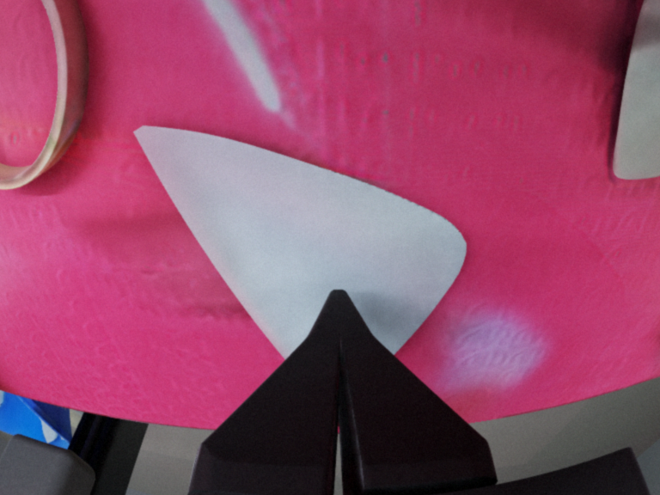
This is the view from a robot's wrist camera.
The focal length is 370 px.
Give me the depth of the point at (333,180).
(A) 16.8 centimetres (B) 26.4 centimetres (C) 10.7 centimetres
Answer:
C
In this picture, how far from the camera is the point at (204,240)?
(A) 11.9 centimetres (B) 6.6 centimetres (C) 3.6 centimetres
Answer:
A
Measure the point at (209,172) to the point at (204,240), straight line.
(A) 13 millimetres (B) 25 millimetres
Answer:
B
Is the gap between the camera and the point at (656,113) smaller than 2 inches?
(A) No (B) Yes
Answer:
A
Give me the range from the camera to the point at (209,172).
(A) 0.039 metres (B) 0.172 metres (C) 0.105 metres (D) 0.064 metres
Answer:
C
